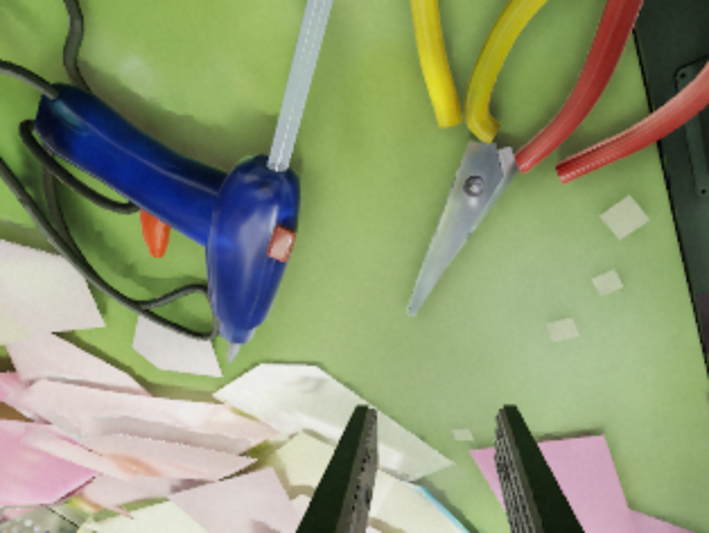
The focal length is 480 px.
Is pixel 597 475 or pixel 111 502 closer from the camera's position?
pixel 597 475

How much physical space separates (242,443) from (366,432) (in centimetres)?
23.4

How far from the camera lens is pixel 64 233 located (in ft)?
0.90

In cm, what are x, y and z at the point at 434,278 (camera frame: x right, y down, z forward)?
(4.2, 0.8, 23.0)

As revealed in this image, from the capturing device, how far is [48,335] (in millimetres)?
341

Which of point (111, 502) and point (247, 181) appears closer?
point (247, 181)

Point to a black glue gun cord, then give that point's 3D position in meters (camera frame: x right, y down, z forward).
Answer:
(141, 308), at (-0.113, 0.027, 0.289)

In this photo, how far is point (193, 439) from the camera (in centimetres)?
35.6

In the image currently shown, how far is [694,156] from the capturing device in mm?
607

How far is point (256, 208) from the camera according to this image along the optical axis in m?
0.21

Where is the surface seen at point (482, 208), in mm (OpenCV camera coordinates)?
(57, -23, 204)

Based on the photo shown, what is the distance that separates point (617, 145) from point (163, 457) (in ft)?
1.16

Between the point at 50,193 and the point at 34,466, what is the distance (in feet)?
0.83

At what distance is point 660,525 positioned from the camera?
0.945 feet

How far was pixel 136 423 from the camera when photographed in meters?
0.36

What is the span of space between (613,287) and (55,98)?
0.25m

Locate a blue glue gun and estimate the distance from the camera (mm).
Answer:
(249, 226), 218 mm

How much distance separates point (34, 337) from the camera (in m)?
0.35

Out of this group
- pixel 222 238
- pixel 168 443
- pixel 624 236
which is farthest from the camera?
pixel 168 443
